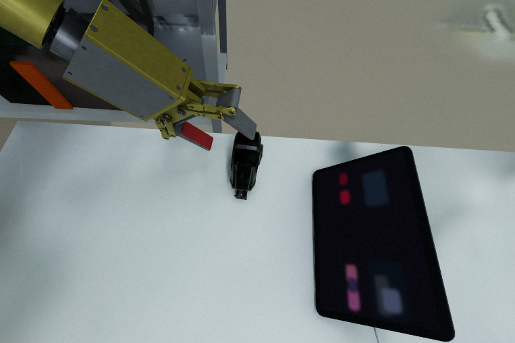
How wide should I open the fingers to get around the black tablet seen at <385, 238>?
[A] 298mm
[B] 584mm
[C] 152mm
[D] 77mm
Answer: C
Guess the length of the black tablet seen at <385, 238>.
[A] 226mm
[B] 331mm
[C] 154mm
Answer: A
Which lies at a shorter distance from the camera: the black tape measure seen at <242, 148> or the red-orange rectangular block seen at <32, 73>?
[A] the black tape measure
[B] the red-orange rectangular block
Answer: A
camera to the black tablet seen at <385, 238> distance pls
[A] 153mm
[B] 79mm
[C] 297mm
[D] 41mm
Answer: C
